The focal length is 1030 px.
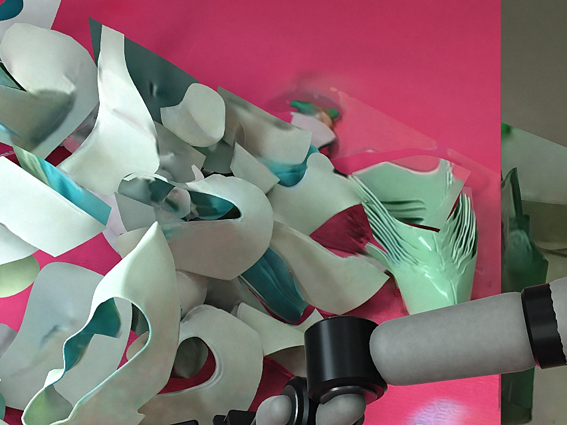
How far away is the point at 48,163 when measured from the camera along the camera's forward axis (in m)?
1.14

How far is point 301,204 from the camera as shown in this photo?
54.31 inches

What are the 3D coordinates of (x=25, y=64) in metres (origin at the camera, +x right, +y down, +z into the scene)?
(-0.345, -0.199, 1.373)

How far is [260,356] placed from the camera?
110.6 cm

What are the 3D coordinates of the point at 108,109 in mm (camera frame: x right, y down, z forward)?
(-215, -127, 1264)

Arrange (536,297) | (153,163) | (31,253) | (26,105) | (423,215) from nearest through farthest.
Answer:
(536,297), (31,253), (153,163), (26,105), (423,215)

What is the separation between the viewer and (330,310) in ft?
4.11

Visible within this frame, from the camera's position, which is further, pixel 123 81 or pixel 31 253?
pixel 123 81

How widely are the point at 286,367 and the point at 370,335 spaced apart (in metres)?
0.40

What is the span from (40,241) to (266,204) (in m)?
0.27

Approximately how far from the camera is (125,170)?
3.909 ft

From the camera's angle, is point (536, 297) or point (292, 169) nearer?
point (536, 297)

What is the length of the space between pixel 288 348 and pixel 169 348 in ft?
0.78

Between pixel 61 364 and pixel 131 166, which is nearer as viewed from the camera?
pixel 61 364

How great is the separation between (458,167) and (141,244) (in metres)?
0.65

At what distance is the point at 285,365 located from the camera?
120.3 cm

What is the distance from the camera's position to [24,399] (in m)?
1.00

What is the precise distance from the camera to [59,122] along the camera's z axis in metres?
1.28

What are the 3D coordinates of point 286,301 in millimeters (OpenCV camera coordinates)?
(3, 111, 1273)

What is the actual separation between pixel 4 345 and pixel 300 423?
17.58 inches

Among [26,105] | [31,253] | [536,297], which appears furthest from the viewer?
[26,105]

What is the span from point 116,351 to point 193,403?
9.6 cm

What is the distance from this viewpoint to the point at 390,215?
130.9 centimetres
